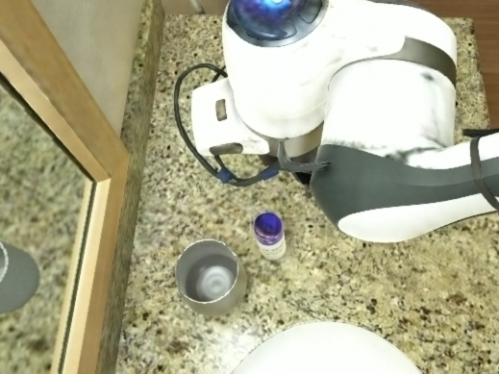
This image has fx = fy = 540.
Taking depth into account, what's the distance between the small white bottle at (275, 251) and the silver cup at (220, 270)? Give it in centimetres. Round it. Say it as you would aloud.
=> Nine centimetres
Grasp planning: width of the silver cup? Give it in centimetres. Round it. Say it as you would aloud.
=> Eight centimetres
